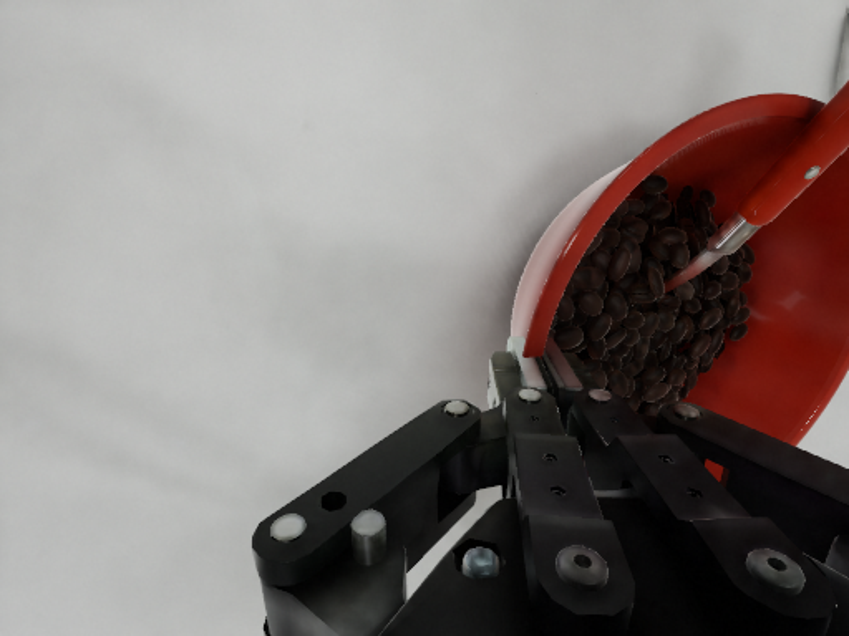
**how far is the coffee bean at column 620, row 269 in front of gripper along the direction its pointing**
28 millimetres

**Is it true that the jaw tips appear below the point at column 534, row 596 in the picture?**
no

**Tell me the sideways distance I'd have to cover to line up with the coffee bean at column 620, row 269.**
right 38 millimetres

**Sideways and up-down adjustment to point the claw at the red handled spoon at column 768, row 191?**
right 76 millimetres / up 54 millimetres

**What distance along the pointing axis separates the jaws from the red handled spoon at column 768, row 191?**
15 millimetres

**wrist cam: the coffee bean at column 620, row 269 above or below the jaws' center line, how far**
up 25 millimetres

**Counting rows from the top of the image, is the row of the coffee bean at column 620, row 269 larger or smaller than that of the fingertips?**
smaller

